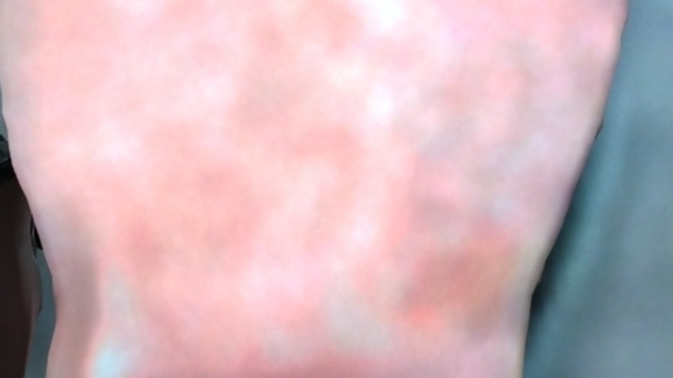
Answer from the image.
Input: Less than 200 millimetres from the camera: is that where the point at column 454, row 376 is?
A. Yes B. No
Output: A. Yes
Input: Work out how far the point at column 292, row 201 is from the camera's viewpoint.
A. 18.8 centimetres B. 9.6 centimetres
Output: B. 9.6 centimetres
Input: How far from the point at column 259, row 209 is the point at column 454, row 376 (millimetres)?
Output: 21 millimetres.
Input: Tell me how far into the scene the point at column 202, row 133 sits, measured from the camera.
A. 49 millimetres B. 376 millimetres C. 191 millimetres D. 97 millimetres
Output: D. 97 millimetres
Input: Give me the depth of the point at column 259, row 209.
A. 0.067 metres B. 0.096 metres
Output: B. 0.096 metres
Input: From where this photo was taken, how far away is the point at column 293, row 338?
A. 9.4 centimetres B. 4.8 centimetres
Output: A. 9.4 centimetres
